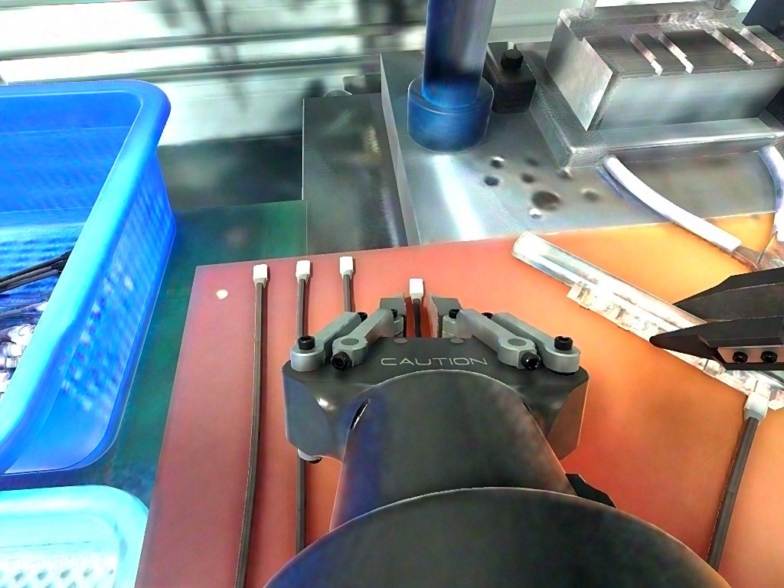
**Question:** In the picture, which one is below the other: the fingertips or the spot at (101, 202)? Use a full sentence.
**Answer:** The fingertips appear below the spot at (101, 202) in the picture.

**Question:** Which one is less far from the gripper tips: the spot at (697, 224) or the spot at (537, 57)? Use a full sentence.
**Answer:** Relative to the fingertips, the closer of the spot at (697, 224) and the spot at (537, 57) is the spot at (697, 224).

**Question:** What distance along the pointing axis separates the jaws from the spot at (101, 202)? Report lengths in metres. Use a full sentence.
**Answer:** The axial distance from the jaws to the spot at (101, 202) is 0.043 m.

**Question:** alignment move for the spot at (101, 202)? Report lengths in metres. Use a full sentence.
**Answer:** Lining the jaws up with the spot at (101, 202) requires a translation of 0.207 m left and 0.053 m up.

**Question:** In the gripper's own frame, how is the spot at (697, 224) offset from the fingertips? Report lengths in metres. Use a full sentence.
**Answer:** Using the gripper's own axes, the move from the fingertips to the spot at (697, 224) is 0.185 m right, 0.039 m up and 0.037 m forward.

